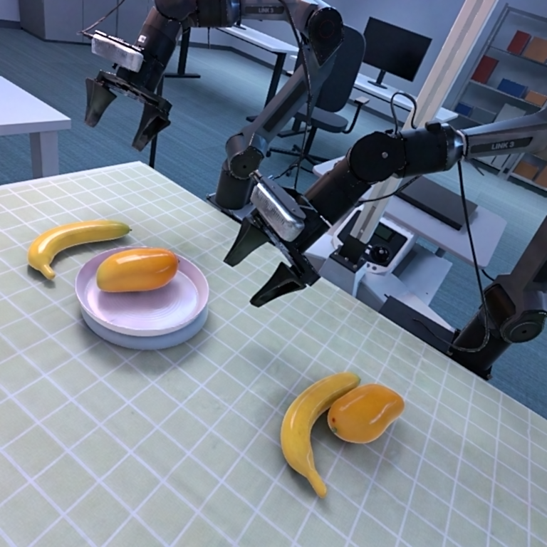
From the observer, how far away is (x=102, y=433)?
0.425 m

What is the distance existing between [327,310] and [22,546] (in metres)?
0.517

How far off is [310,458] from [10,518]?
11.53 inches

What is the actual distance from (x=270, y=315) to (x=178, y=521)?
1.096ft

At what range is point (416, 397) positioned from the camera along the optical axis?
0.601 metres

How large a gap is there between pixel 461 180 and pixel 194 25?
49.7cm

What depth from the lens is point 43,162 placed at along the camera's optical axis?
3.538 feet

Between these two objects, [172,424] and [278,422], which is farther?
[278,422]

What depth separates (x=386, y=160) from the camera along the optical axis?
45.8cm

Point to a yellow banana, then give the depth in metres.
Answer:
(345, 382), 0.538 metres

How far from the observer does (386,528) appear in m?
0.432

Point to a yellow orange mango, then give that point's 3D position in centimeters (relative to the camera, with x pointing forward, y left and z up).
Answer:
(357, 420), at (47.5, -10.2, -18.0)

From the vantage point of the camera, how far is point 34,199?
0.720m

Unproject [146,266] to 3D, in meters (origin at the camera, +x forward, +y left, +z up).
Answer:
(0.547, 0.179, 0.011)

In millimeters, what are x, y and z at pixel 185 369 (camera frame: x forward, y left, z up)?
(521, 118, -129)

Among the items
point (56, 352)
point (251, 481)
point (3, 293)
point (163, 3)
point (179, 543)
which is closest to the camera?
point (179, 543)

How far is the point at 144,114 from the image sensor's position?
0.613 metres

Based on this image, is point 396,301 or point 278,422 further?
point 396,301

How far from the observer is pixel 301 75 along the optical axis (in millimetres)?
729
